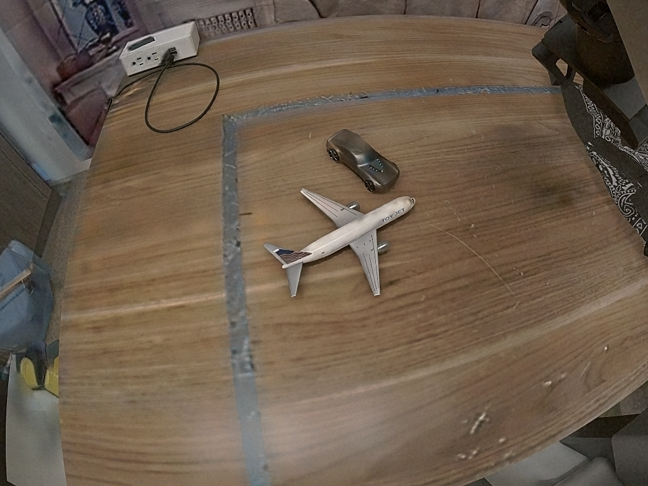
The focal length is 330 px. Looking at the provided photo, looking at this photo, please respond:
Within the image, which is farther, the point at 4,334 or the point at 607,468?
the point at 4,334

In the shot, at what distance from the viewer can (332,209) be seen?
322mm

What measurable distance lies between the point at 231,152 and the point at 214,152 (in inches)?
0.89

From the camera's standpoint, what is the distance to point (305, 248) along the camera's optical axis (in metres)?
0.294

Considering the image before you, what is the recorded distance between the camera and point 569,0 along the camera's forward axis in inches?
4.85

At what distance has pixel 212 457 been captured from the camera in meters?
0.231

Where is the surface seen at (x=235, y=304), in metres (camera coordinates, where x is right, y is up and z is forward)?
(-0.081, -0.057, 0.295)

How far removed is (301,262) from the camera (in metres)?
0.290

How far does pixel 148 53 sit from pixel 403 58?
0.435 metres

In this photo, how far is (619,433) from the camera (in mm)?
335

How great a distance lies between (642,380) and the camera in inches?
9.12

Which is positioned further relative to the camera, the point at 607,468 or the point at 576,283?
the point at 607,468

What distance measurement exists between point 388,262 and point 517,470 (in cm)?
62.0

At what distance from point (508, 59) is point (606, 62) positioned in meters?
0.422

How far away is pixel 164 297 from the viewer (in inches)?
11.75

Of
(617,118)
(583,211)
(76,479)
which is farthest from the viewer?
(583,211)

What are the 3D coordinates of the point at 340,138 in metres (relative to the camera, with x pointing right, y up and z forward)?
(0.019, 0.115, 0.357)
